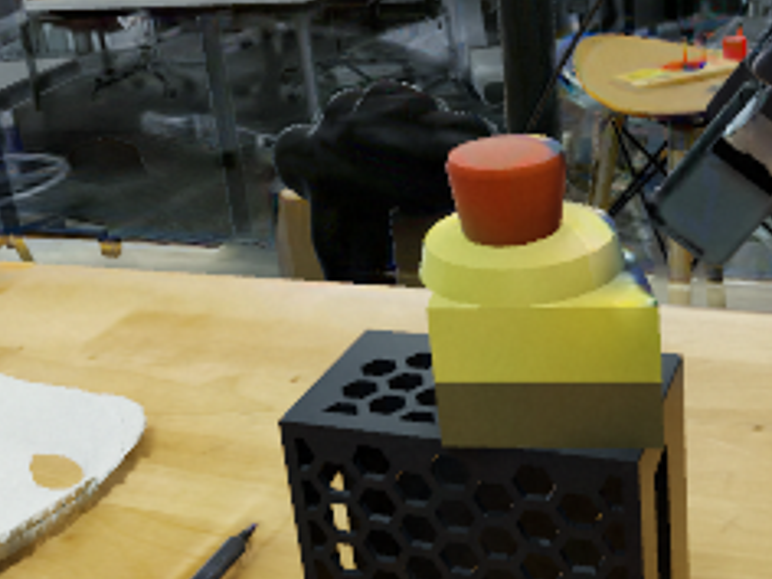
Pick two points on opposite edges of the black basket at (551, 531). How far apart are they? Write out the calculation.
True size ≈ 15.3 cm
Opposite edges: (297, 535), (689, 568)
Size in pixels = √((689 − 297)² + (568 − 535)²) = 393 px
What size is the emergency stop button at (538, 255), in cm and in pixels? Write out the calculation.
True size ≈ 10.5 cm
Opposite edges: (534, 134), (545, 447)
Size in pixels = √((545 − 534)² + (447 − 134)²) = 313 px
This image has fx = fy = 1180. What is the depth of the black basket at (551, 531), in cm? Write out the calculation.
Depth = focal length × true size / size in pixels = 1180 × 15.3 / 393 = 45.9 cm
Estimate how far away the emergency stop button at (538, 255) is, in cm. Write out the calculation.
Depth = focal length × true size / size in pixels = 1180 × 10.5 / 313 = 39.6 cm
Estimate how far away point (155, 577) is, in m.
0.578
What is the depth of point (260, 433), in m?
0.701
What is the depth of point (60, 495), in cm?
62.6
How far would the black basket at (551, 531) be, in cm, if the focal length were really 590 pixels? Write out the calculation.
Depth = focal length × true size / size in pixels = 590 × 15.3 / 393 = 23.0 cm
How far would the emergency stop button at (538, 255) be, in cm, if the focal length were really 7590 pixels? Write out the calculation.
Depth = focal length × true size / size in pixels = 7590 × 10.5 / 313 = 254.6 cm
